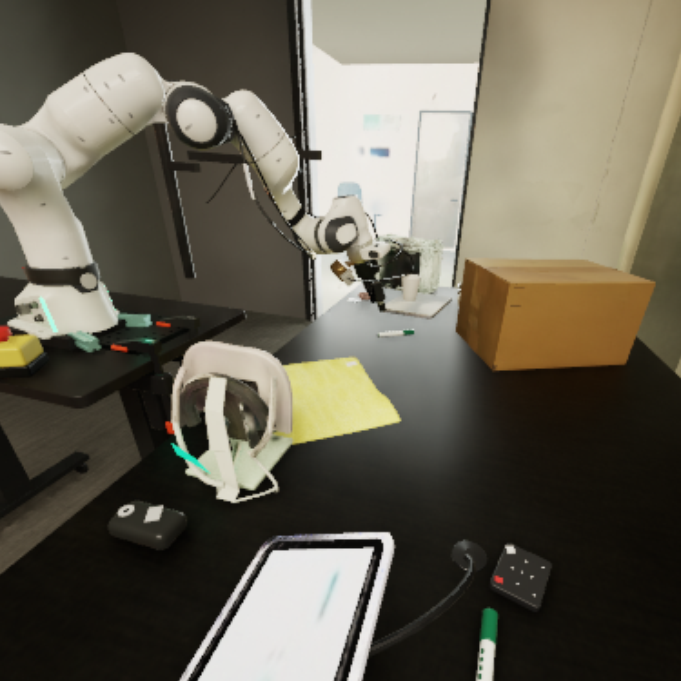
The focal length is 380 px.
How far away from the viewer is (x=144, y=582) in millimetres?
517

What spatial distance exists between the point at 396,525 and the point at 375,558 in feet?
0.548

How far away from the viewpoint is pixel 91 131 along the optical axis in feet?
2.746

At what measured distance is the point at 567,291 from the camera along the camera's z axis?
99.9 centimetres

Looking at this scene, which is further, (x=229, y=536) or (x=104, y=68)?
(x=104, y=68)

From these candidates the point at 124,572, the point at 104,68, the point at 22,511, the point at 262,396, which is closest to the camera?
the point at 124,572

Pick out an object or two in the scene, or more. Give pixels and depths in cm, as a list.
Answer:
- brown cardboard box [547, 295]: 99.9 cm
- emergency stop button [4, 358]: 79.4 cm
- flat square slab [438, 304]: 163.6 cm
- yellow cloth [349, 398]: 94.7 cm

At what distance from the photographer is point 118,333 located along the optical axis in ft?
3.254

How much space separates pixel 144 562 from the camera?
0.547 meters

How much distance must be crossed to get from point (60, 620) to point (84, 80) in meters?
0.875

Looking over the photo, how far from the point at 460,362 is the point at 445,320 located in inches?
15.19

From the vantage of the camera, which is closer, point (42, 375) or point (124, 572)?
point (124, 572)

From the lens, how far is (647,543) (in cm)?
51.3

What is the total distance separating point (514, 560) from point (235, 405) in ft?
1.805

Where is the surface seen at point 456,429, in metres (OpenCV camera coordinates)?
(0.263, 0.203, 0.815)

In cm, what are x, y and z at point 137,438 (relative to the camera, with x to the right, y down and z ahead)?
(-54.6, 27.9, 110.4)

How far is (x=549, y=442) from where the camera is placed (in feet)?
2.492

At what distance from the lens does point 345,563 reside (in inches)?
16.97
